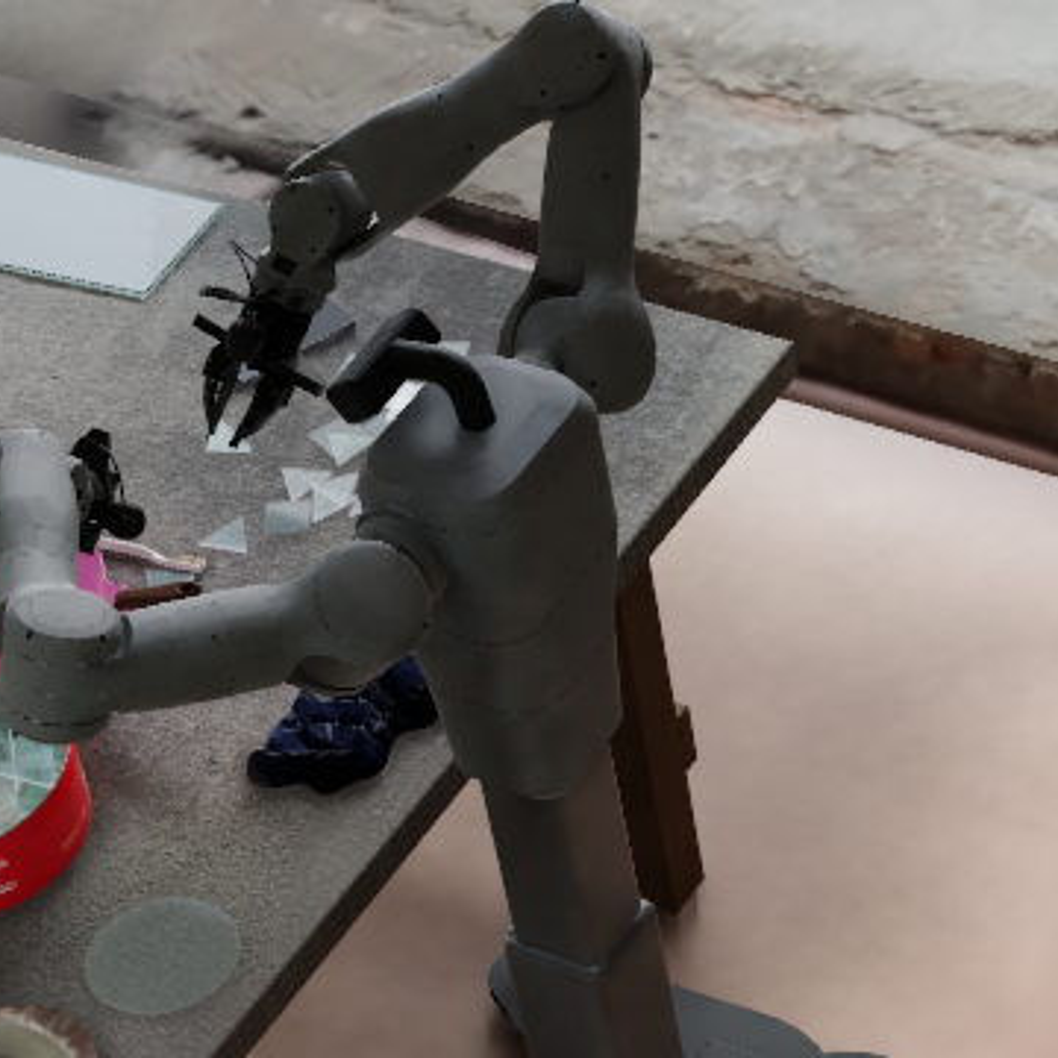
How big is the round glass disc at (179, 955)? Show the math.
Physical span ~ 15.3 cm
Edges: (85, 955), (240, 955)
Apparent span = 240 - 85 = 155 px
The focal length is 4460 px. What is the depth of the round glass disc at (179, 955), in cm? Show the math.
Depth = focal length * physical span / apparent span = 4460 * 15.3 / 155 = 440.2 cm
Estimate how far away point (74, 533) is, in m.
3.980
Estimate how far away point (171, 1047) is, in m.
4.218
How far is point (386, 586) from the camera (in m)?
3.950
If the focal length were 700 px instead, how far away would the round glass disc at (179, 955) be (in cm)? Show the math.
Depth = focal length * physical span / apparent span = 700 * 15.3 / 155 = 69.1 cm
